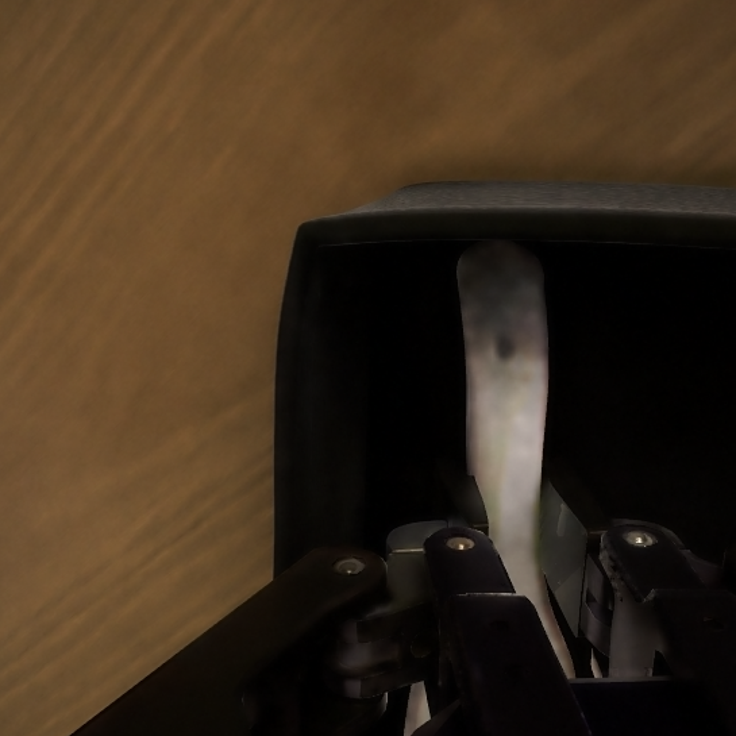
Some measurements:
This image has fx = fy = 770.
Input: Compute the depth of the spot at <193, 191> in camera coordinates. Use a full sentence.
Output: Measured from the camera, the spot at <193, 191> is 20.0cm away.
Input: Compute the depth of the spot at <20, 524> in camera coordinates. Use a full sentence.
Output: Measured from the camera, the spot at <20, 524> is 24.3cm away.
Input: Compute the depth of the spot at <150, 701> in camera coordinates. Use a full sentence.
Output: Measured from the camera, the spot at <150, 701> is 8.9cm away.
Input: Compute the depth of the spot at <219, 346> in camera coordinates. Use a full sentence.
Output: Measured from the camera, the spot at <219, 346> is 21.0cm away.
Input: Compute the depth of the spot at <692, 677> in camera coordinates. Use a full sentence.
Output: Measured from the camera, the spot at <692, 677> is 8.9cm away.
